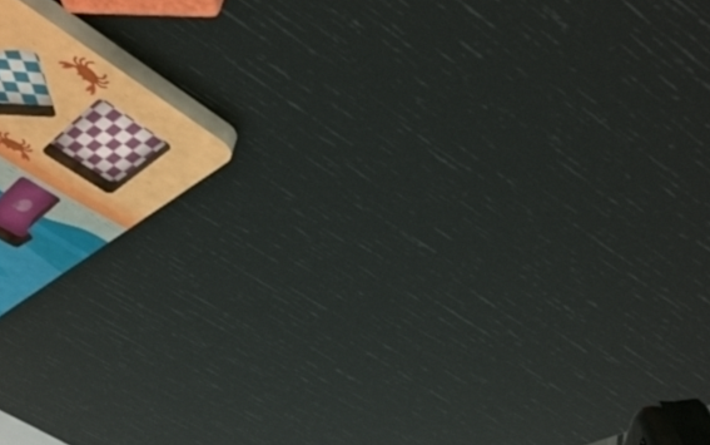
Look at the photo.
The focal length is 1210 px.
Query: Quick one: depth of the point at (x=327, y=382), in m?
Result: 0.43 m or so.
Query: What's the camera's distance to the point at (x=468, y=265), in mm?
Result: The point at (x=468, y=265) sits about 356 mm away.
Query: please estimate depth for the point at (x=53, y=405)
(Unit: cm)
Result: About 48 cm.
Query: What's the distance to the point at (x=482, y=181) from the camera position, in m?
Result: Estimated at 0.33 m.
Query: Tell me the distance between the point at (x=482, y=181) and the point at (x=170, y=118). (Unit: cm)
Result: Roughly 8 cm.
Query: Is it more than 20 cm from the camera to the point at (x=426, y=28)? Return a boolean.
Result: True
